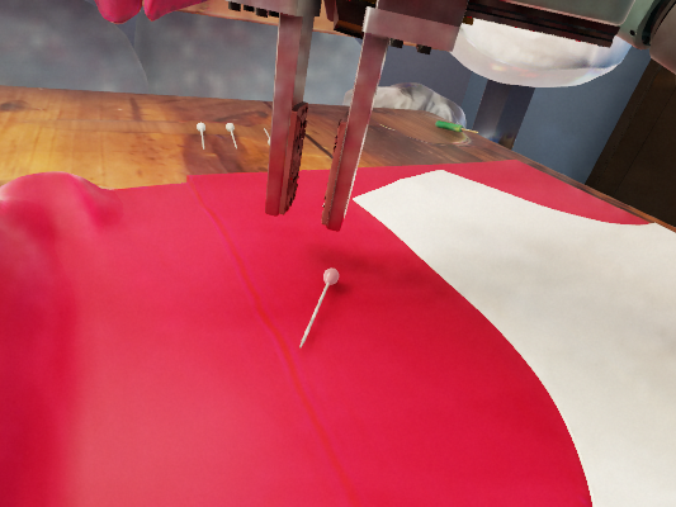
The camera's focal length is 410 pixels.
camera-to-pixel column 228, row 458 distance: 3.7 in
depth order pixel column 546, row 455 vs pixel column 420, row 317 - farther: Pixel column 420, row 317
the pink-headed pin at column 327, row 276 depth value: 5.9 in
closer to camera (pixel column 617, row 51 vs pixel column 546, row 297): Pixel column 546, row 297
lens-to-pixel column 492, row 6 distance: 4.3 in
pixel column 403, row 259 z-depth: 7.1 in
